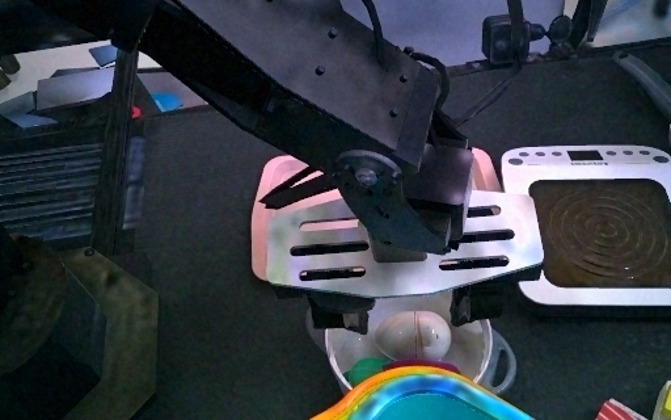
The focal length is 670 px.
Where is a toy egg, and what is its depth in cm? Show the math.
Pixel: (408, 334)
Edge pixels: (374, 335), (450, 335)
Apparent size = 450 − 374 = 76 px
Physical size ≈ 5.6 cm
Distance = focal length × physical size ÷ apparent size = 670 × 5.6 ÷ 76 = 49.4 cm
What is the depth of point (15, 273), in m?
0.451
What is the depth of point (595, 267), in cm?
51.8
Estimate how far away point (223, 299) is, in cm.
56.6
